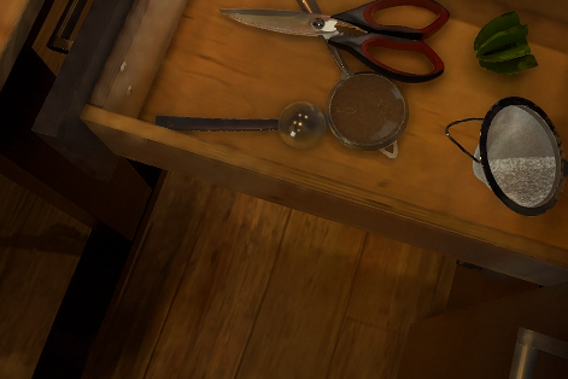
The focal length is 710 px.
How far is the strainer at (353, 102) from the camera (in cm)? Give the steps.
Actual size ~ 7.3 cm
Edge pixels: (334, 135), (373, 71)
Apparent size = sqrt((373 - 334)**2 + (135 - 71)**2) = 75 px
Distance from the camera = focal length * actual size / apparent size = 710 * 7.3 / 75 = 69.1 cm
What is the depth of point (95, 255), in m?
1.01
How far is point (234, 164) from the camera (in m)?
0.54
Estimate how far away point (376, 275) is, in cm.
120.7
